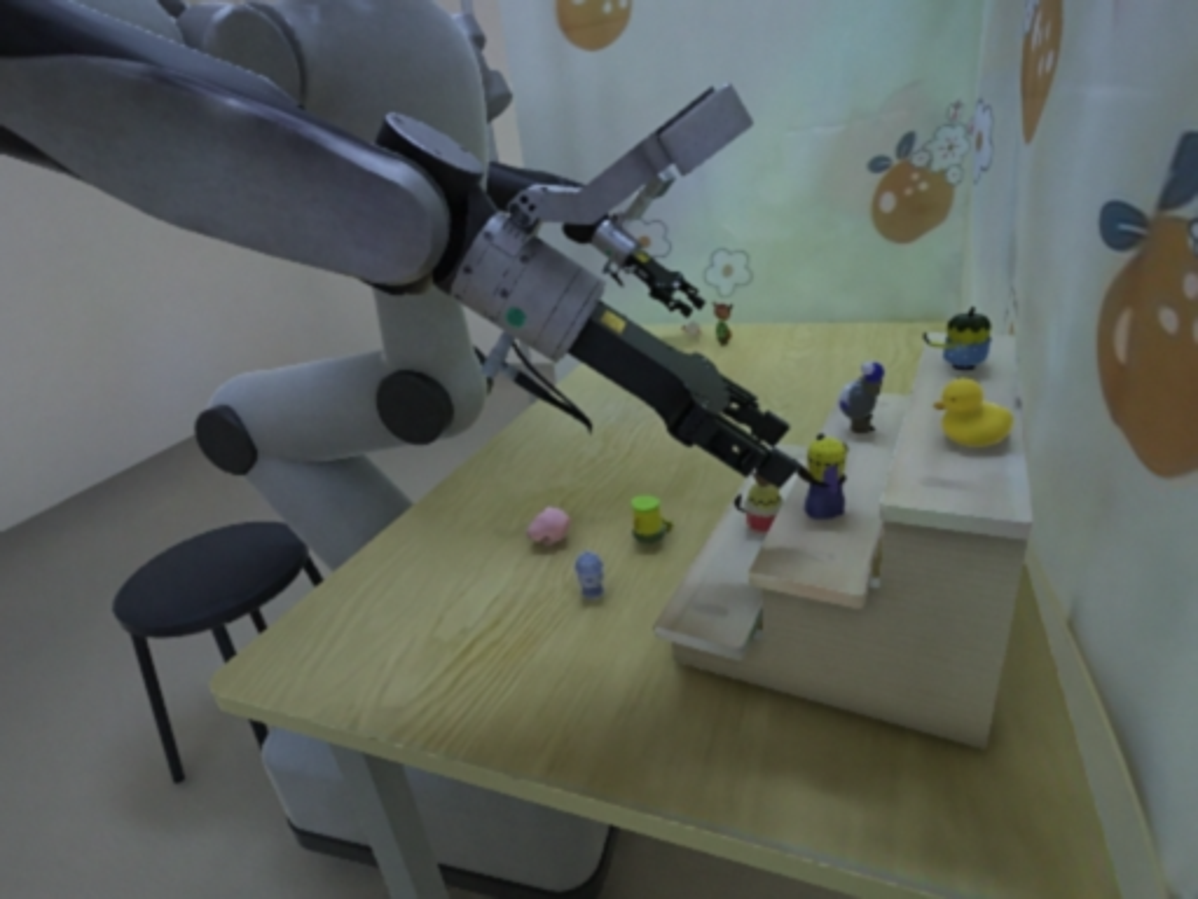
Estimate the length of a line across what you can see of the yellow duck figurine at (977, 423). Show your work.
Real span ≈ 3.9 cm
Endpoints: (943, 391), (998, 442)
Apparent span = √((998 - 943)² + (442 - 391)²) = 75 px
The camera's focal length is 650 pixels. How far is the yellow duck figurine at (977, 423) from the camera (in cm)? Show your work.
Depth = focal length × real span / apparent span = 650 × 3.9 / 75 = 33.8 cm
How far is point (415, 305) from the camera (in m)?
0.812
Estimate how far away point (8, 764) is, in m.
1.438
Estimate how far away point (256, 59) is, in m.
0.537
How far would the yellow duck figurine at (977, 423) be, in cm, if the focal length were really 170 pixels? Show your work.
Depth = focal length × real span / apparent span = 170 × 3.9 / 75 = 8.8 cm
